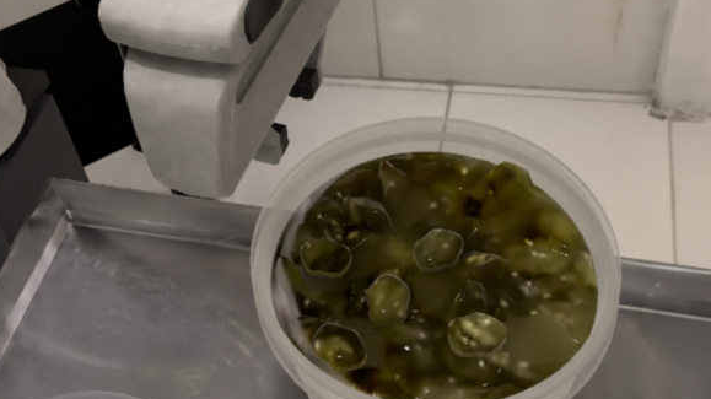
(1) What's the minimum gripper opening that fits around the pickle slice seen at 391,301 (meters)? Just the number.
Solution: 0.023
